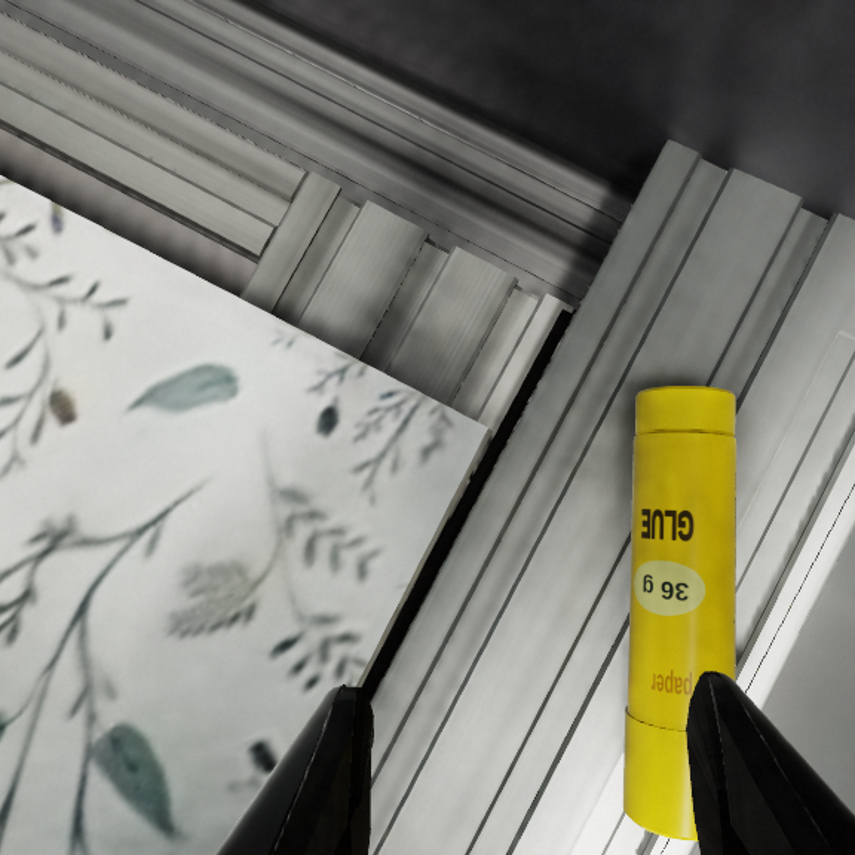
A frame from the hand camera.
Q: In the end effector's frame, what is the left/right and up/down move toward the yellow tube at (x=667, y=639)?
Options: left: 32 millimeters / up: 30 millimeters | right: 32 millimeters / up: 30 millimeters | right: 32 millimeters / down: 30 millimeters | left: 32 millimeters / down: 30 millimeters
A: right: 32 millimeters / down: 30 millimeters
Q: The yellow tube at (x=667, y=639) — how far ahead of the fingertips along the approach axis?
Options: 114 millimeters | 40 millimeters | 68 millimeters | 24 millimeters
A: 40 millimeters
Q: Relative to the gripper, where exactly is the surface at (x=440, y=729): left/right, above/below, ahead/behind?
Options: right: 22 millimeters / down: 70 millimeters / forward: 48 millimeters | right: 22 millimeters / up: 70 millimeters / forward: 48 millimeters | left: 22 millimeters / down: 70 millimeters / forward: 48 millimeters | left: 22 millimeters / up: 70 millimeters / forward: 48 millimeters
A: left: 22 millimeters / down: 70 millimeters / forward: 48 millimeters
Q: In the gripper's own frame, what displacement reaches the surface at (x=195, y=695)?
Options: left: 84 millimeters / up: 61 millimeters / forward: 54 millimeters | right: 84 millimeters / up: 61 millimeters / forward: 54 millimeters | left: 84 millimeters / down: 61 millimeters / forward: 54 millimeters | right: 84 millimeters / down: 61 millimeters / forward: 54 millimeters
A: left: 84 millimeters / down: 61 millimeters / forward: 54 millimeters
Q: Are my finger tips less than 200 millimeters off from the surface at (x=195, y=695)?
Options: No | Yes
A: Yes
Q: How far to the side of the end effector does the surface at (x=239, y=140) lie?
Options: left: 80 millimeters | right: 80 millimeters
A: left: 80 millimeters
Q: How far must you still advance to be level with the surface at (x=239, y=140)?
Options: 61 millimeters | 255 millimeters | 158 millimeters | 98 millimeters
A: 158 millimeters
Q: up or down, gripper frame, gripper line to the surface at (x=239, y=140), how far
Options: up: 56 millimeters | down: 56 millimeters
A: up: 56 millimeters
